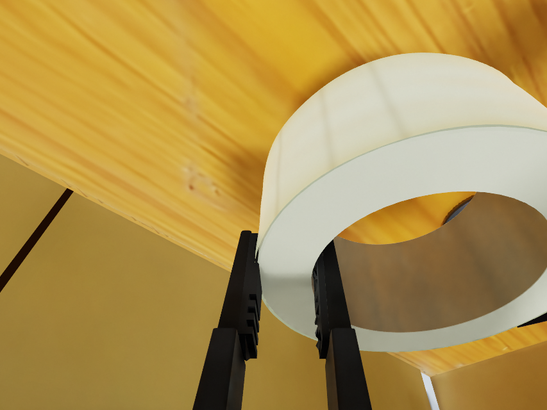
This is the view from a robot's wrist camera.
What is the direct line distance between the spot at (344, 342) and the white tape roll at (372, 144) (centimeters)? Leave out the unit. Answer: 4.9
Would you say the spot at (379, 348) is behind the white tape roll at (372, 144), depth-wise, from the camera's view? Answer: yes
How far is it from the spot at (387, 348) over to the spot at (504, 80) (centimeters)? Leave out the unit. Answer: 11.3
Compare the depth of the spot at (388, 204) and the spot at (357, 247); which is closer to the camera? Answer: spot at (388, 204)
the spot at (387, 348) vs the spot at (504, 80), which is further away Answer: spot at (387, 348)
